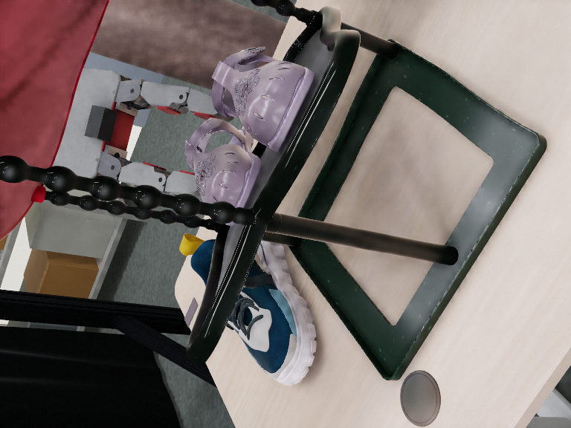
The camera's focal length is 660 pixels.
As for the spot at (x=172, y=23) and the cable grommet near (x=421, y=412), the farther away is the spot at (x=172, y=23).
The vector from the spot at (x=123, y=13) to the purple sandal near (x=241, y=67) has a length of 17 inches.
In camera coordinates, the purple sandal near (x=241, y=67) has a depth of 26 inches.
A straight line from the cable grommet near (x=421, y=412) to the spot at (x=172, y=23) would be 28 inches long.
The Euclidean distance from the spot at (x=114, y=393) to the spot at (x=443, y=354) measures 74 inches.
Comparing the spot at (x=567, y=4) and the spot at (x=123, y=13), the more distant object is the spot at (x=123, y=13).
